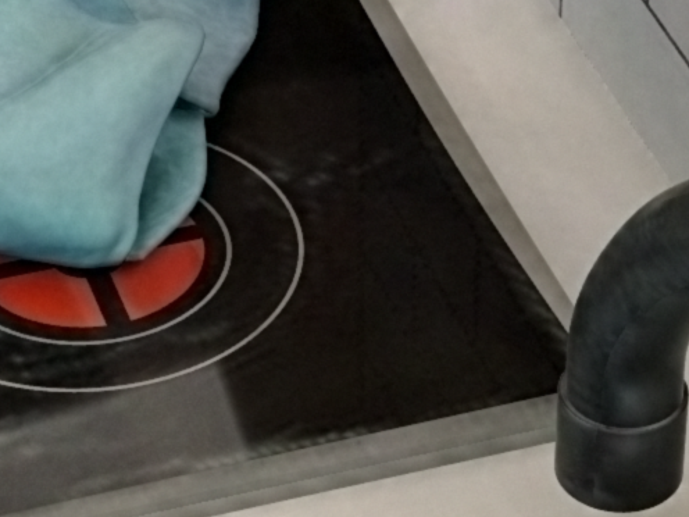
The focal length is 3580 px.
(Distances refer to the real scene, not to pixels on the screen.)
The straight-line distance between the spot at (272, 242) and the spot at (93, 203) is 4.2 cm.
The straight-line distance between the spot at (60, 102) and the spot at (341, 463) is 10.3 cm.
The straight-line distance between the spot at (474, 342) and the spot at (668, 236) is 16.7 cm.
